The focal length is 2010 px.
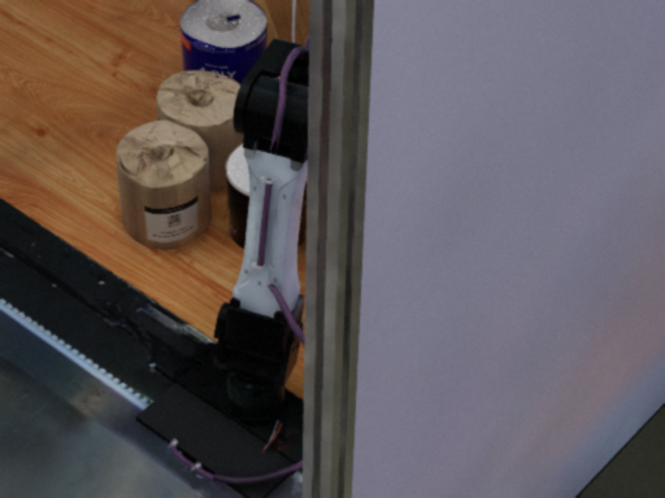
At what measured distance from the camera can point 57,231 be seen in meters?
2.439

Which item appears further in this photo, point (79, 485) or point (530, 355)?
point (79, 485)

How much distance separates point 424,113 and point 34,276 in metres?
0.997

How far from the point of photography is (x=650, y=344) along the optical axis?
2204 millimetres

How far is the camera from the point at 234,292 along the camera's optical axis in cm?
213.7

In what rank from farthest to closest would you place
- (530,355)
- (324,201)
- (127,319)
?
(127,319) > (530,355) > (324,201)

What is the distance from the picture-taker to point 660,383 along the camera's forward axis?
2.308m

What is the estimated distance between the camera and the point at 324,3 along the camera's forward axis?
1.258 m

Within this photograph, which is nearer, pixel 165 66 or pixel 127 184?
pixel 127 184

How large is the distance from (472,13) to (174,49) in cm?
125.2

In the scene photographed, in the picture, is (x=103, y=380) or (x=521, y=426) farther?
(x=103, y=380)

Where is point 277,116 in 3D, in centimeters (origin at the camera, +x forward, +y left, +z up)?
(200.6, 5.5, 13.3)

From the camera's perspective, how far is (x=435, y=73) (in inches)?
57.78

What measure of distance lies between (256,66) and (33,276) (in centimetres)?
48.4

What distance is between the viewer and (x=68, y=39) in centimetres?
268.6

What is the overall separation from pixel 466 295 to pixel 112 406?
651 millimetres

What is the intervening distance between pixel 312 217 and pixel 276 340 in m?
0.754

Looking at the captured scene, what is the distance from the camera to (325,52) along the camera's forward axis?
1294mm

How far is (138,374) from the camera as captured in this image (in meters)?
2.278

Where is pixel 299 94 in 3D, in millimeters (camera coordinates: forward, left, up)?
(2015, 33, 156)

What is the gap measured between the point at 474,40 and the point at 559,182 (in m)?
0.301

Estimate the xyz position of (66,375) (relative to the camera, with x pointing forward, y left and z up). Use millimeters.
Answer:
(2276, 301, -143)

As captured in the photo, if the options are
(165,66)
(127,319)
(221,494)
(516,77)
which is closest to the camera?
(516,77)
